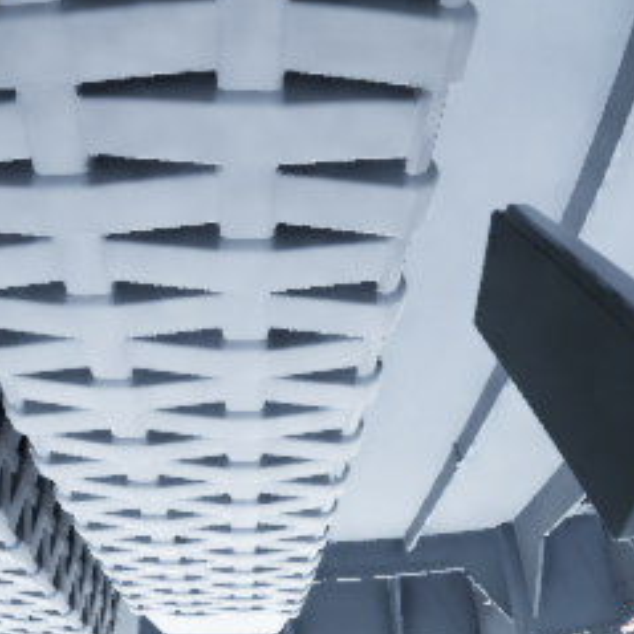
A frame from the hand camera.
Give me the direct distance from point (x=314, y=359) to the grey table leg at (x=234, y=139). 3.7cm
distance from point (x=163, y=537) to point (x=553, y=30)? 14.2cm
what depth is the grey table leg at (x=234, y=139) at 5.3cm
From where this photo was taken, how far away is point (x=306, y=332)? 8.0cm
What's the camera's distance to point (x=25, y=510)? 14.3cm
